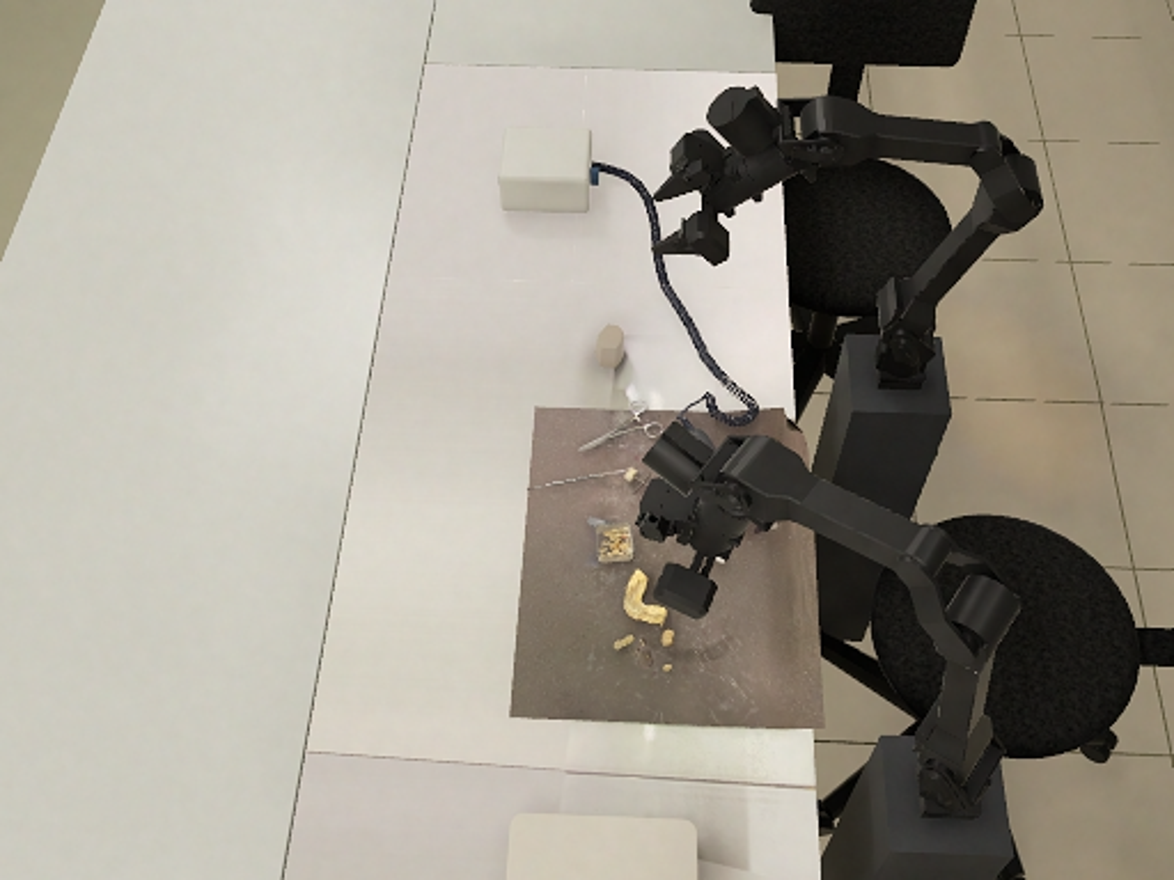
Does the control box @ x=558, y=163 measure wider than 0.28m across?
Answer: nope
Tell me the distance from the viewpoint to the dark coiled handpiece cord. No need to be exact.
Answer: about 1.9m
Please tell me the depth of the yellow dental model as seen from the camera. No need to be exact.
Answer: about 1.6m
In the actual world, the yellow dental model @ x=634, y=592 is how far from the control box @ x=558, y=163? No need to be exact.
Answer: about 0.7m
